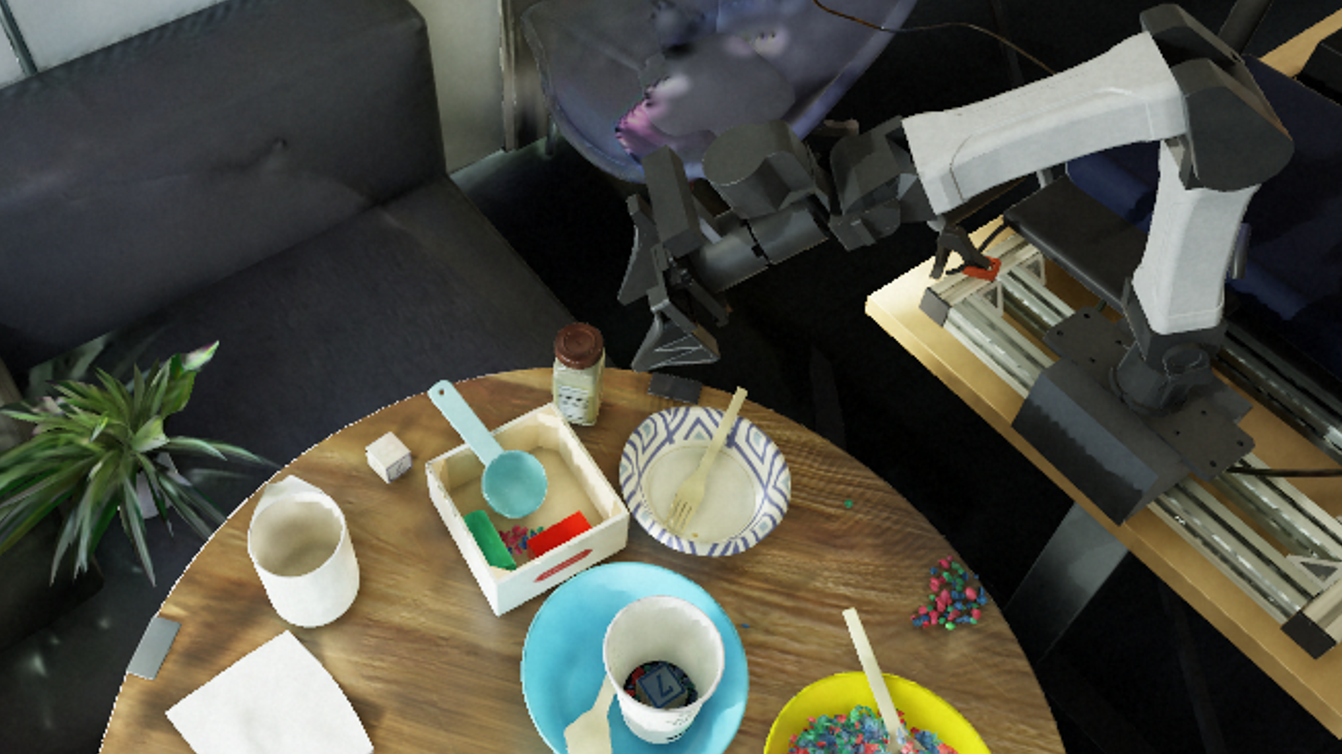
Question: Estimate the cream cylindrical container at (327, 575)'s real width, not how big it looks in the image. No need to be exact.
Answer: ~8 cm

Question: How long do you think the cream cylindrical container at (327, 575) is? No need to be exact.
Answer: ~12 cm

Question: Now determine: the white napkin at (285, 703) or the potted plant, which is farther from the camera?
Answer: The potted plant

